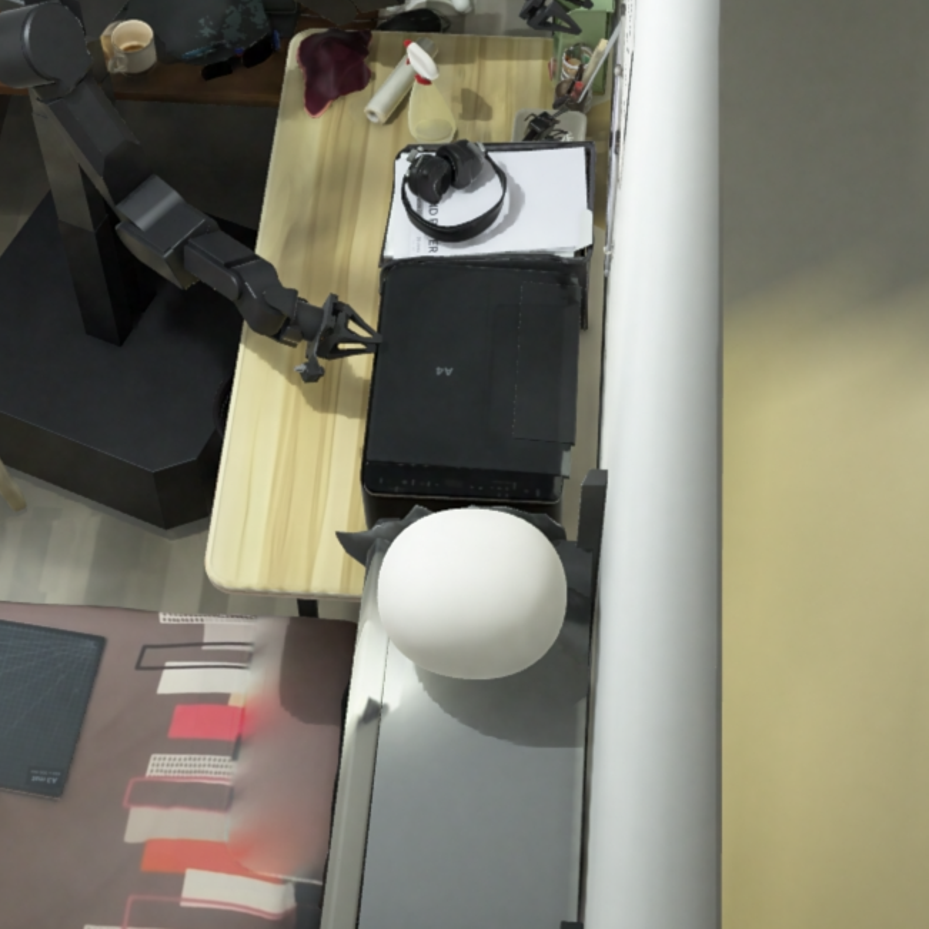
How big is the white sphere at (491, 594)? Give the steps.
Real span ≈ 24.5 cm
Edges: (378, 594), (566, 594)
Span in pixels = 566 - 378 = 188 px
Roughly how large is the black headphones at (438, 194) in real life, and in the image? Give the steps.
Real span ≈ 17.3 cm
Edges: (402, 202), (506, 181)
Span in pixels = √((506 - 402)² + (202 - 181)²) = 106 px
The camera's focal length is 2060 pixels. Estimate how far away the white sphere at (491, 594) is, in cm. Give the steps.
Depth = focal length × real span / span in pixels = 2060 × 24.5 / 188 = 268.5 cm
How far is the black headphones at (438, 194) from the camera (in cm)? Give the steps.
Depth = focal length × real span / span in pixels = 2060 × 17.3 / 106 = 336.2 cm
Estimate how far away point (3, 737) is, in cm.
340.3
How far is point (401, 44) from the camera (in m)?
3.818
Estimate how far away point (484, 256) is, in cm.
330.7
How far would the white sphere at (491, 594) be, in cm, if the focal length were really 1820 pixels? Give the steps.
Depth = focal length × real span / span in pixels = 1820 × 24.5 / 188 = 237.2 cm
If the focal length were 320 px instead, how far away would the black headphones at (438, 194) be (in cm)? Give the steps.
Depth = focal length × real span / span in pixels = 320 × 17.3 / 106 = 52.2 cm
